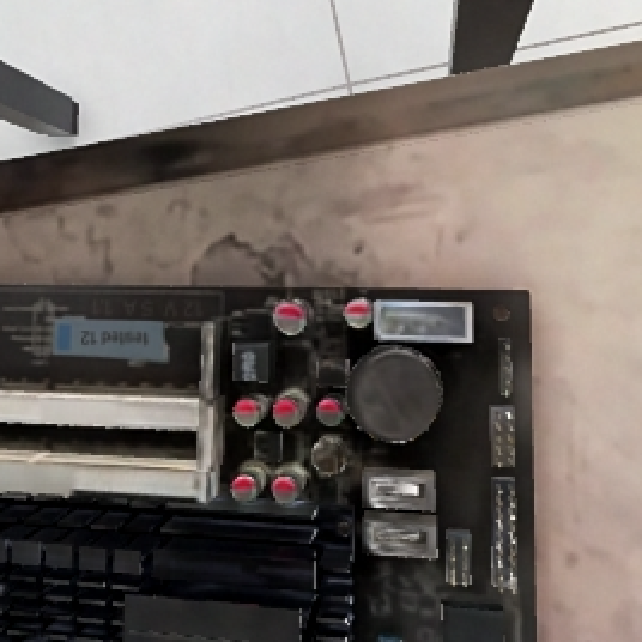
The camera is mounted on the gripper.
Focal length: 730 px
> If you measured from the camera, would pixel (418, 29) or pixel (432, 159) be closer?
pixel (432, 159)
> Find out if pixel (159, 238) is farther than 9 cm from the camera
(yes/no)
yes
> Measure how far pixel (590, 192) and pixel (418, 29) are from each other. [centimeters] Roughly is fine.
67 cm
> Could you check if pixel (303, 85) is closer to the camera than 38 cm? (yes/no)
no
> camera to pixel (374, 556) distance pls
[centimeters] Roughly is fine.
18 cm
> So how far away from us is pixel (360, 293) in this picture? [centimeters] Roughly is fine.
18 cm
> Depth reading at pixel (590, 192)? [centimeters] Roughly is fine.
17 cm
